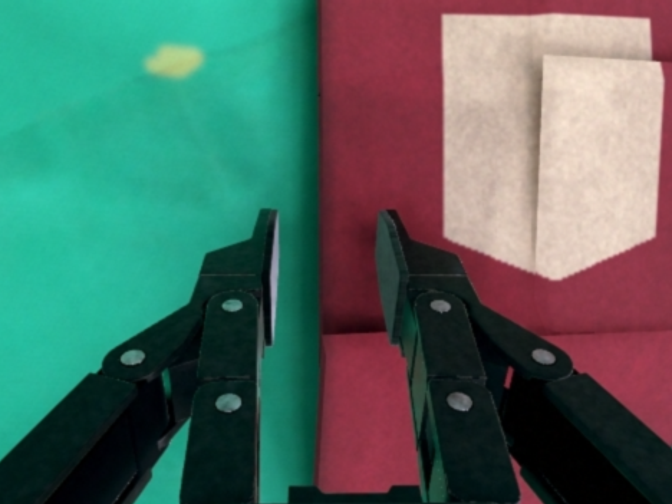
**In this picture, the surface at column 366, row 200 is left of the gripper or right? Use a full sentence.**
For alignment with the surface at column 366, row 200, the direction of travel is right.

**how far forward along the gripper's axis is the surface at column 366, row 200 relative to the finger tips
Use a full sentence.**
Projected onto the approach axis, the distance from the fingertips to the surface at column 366, row 200 comes to 0.010 metres.

**The surface at column 366, row 200: how far above or below the gripper axis, as the wrist camera sees it? Use a full sentence.**
According to the wrist camera, the surface at column 366, row 200 sits relative to the claw's center line at 0.005 metres up.

